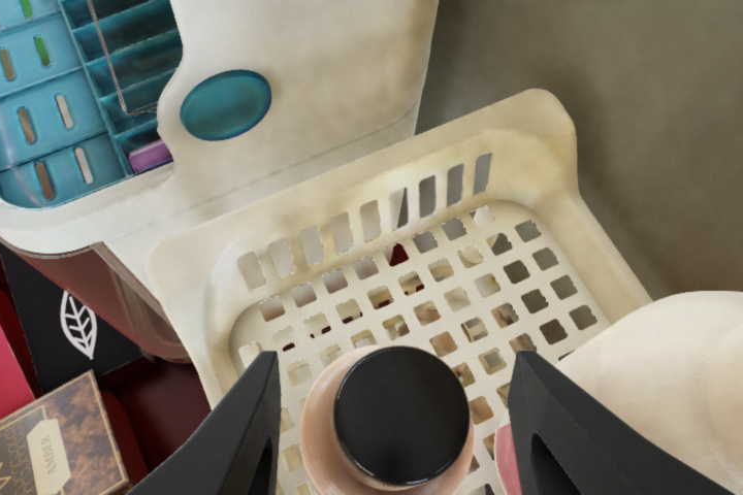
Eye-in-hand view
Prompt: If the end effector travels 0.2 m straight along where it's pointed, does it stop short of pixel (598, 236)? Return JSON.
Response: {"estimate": false}

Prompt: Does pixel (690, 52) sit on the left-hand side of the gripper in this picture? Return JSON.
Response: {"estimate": false}

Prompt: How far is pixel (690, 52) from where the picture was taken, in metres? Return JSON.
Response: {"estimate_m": 0.185}

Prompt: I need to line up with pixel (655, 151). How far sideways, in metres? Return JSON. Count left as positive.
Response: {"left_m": -0.102}

